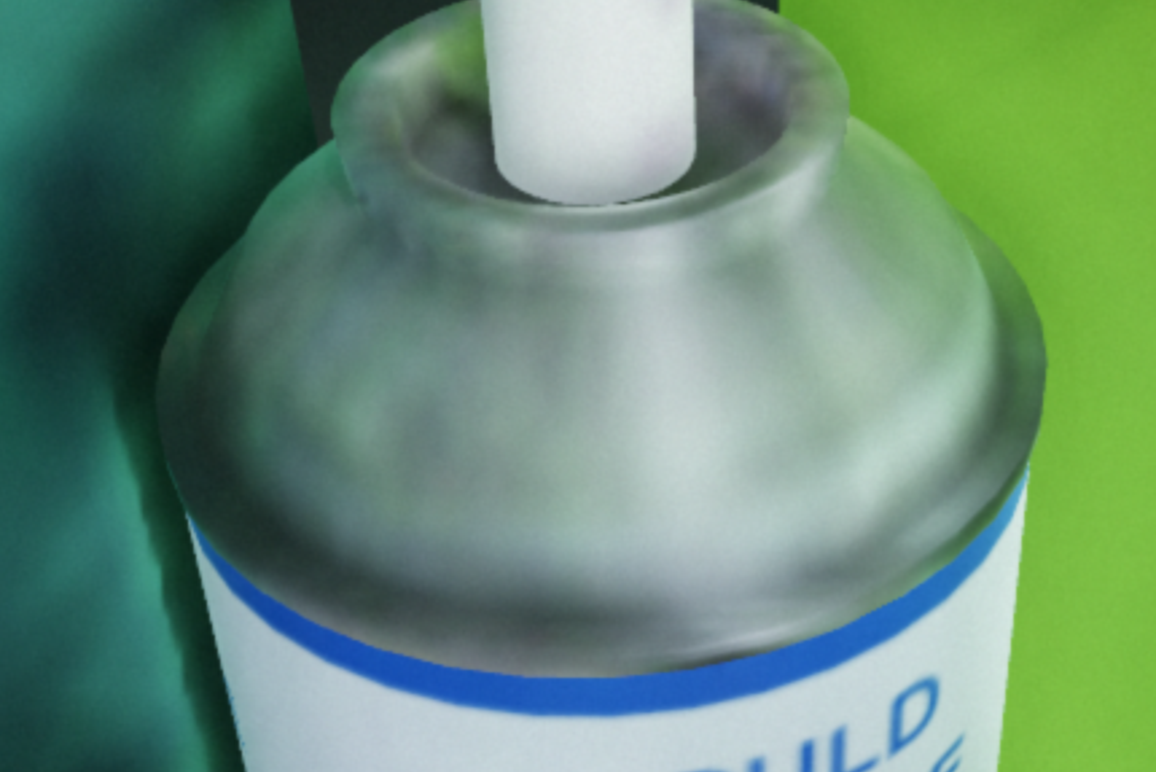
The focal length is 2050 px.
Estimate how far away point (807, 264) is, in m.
0.126
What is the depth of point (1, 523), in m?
0.145
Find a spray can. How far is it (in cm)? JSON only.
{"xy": [512, 614], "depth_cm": 12.1}
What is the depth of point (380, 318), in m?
0.124
